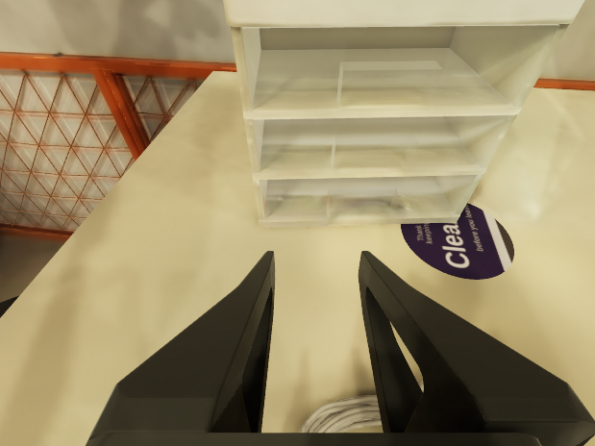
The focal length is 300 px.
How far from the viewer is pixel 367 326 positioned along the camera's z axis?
112 millimetres

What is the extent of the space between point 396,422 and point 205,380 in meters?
0.069

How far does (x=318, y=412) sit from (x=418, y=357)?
0.173 m

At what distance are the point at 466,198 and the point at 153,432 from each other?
0.346 m

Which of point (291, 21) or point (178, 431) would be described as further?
point (291, 21)

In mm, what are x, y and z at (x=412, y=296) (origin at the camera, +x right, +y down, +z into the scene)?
(32, 20, 83)

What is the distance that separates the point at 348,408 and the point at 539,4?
0.972ft

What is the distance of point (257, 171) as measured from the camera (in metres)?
0.284

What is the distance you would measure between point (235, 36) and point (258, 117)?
5.8 cm

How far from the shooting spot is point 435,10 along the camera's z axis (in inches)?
7.38

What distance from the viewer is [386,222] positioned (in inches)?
13.30

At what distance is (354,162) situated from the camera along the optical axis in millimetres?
296

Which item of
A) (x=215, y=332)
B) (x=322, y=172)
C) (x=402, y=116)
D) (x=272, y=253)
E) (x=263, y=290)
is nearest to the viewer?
(x=215, y=332)

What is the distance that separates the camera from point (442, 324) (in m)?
0.069

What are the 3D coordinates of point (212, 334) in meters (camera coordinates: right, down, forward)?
(-0.019, 0.025, 0.066)

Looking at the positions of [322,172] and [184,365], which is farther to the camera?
[322,172]

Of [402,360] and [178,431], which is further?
[402,360]

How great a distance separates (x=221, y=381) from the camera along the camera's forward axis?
0.173ft

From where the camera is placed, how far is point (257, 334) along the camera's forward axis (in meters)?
0.106

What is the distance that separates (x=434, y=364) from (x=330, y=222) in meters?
0.275

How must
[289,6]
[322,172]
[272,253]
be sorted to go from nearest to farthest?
[272,253]
[289,6]
[322,172]

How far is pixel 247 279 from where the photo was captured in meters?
0.094

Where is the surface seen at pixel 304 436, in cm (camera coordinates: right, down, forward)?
(0.1, 3.2, 4.5)
